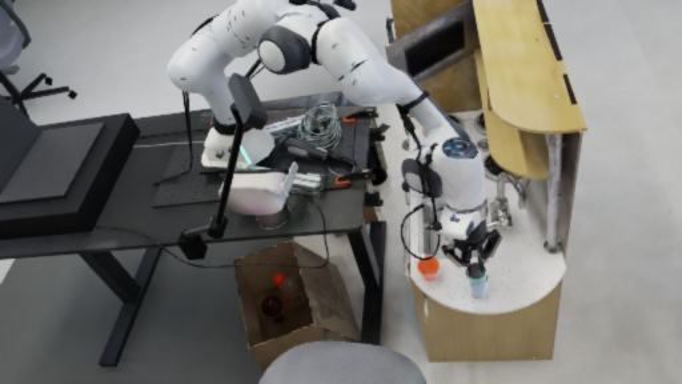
From this vantage point, how far off is the coiled grey cable seen at (x=333, y=115)? Answer in a sentence.
=> From the lens, the coiled grey cable seen at (x=333, y=115) is about 1.65 m away.
So how far away from us is the headset seen at (x=275, y=190) in this picture? Answer in a sentence.
=> The camera sees the headset seen at (x=275, y=190) at a depth of 1.35 m.
What's nearer the camera in this picture, pixel (x=412, y=24) or the faucet seen at (x=501, y=183)? Answer in a sentence.
=> Between pixel (x=412, y=24) and the faucet seen at (x=501, y=183), the lens is nearest to the faucet seen at (x=501, y=183).
Range to pixel (x=562, y=71)? Answer in a sentence.
=> Pixel (x=562, y=71) appears at a camera distance of 1.22 m.
the depth at pixel (x=77, y=200)? Answer in a sentence.
=> The camera is separated from pixel (x=77, y=200) by 1.59 m.
Does pixel (x=596, y=79) lie farther from the camera than pixel (x=308, y=116)?
=> Yep.
At what distance from the camera does pixel (x=216, y=122) appear? Answer in a sentence.
=> From where the picture was taken, pixel (x=216, y=122) is about 1.53 m away.
Estimate the camera's range to pixel (x=321, y=147). Answer in a sentence.
=> The camera sees pixel (x=321, y=147) at a depth of 1.62 m.
